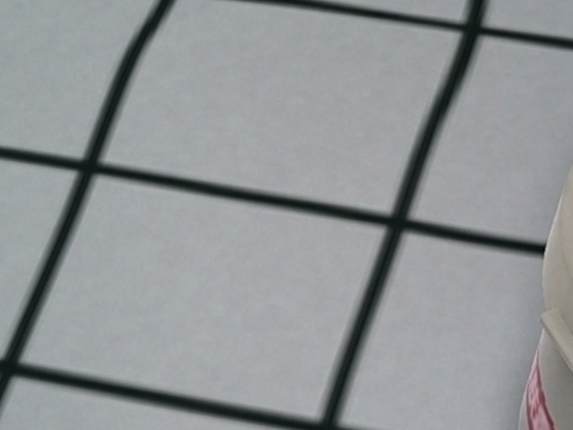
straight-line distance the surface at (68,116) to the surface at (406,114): 50 millimeters
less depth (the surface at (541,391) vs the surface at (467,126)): the surface at (541,391)
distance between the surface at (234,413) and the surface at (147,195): 42 millimeters
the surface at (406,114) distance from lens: 361 millimeters
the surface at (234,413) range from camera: 328 millimeters
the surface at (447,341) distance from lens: 333 millimeters
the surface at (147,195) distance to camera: 355 millimeters
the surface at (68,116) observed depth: 367 millimeters
